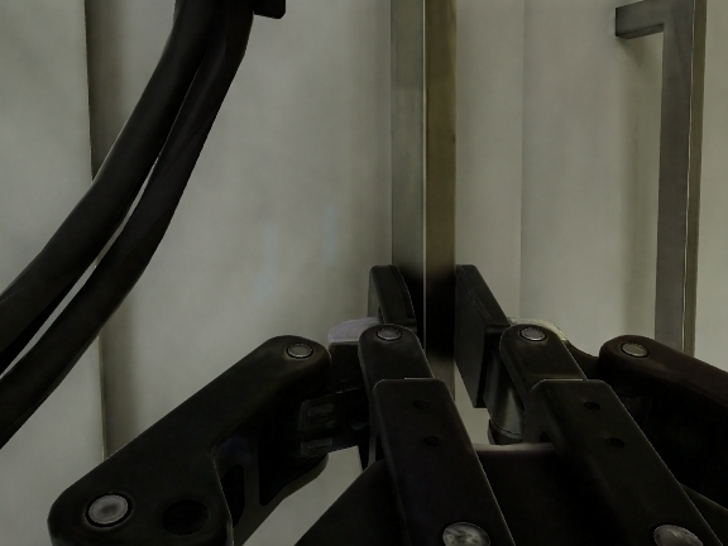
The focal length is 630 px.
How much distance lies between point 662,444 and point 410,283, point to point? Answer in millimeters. 66 millimeters
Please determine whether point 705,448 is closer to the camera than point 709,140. yes
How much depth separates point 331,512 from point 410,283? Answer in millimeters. 75 millimeters
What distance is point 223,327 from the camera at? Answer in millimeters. 158 millimeters
